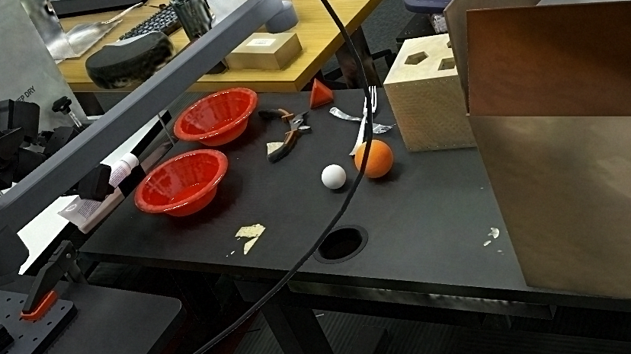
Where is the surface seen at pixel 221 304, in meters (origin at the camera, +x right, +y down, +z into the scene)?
(-0.265, 0.360, 2.394)

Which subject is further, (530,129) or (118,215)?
(118,215)

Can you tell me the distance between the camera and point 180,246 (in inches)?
55.83

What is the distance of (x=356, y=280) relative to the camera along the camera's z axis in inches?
47.44

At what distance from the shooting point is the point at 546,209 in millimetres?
963

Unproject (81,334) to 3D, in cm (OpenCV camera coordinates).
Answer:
(-27.6, 18.6, 100.7)

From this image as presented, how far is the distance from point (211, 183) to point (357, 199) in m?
0.265

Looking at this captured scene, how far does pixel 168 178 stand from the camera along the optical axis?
5.105 feet

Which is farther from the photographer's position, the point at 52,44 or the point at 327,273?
the point at 52,44

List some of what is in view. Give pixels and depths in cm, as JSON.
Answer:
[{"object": "cylindrical container", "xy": [187, 13], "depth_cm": 196.4}, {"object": "red bowl", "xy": [210, 119], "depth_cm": 172.5}]

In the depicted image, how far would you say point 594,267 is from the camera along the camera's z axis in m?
0.987

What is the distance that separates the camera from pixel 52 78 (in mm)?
1962

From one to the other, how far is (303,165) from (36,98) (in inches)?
30.20

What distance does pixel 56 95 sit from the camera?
197.1 centimetres

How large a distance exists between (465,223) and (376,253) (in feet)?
0.444

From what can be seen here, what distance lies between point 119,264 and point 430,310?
1801 mm

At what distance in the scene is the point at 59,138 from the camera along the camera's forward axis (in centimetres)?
143.4

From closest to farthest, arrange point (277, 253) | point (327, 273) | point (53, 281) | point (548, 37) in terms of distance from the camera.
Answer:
point (548, 37) < point (53, 281) < point (327, 273) < point (277, 253)
